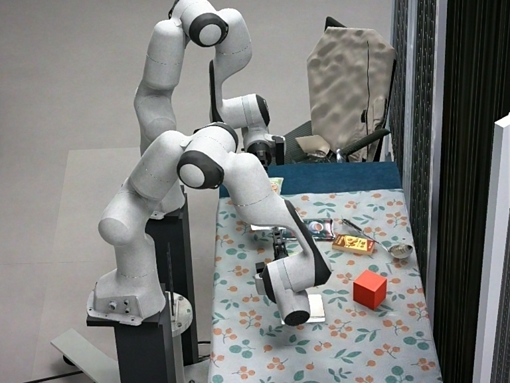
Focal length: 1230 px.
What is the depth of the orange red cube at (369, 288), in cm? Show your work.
Physical size ≈ 9.7 cm
Endpoints: (362, 305), (376, 274)
Apparent size = √((376 - 362)² + (305 - 274)²) = 34 px
Depth = focal length · physical size / apparent size = 1230 · 9.7 / 34 = 350.9 cm
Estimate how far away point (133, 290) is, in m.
3.412
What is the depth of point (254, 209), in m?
3.095
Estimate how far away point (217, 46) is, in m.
3.661
